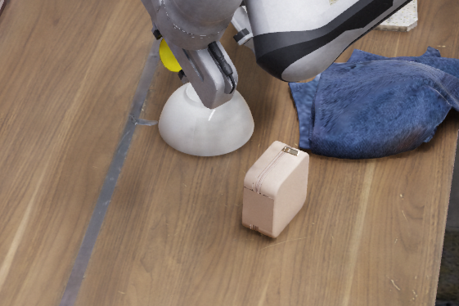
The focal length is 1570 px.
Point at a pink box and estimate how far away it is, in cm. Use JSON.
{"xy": [287, 173], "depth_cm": 206.6}
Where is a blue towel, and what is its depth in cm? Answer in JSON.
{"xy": [348, 119], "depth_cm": 223.3}
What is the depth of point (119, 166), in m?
2.237
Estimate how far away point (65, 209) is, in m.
2.170
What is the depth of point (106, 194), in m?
2.192
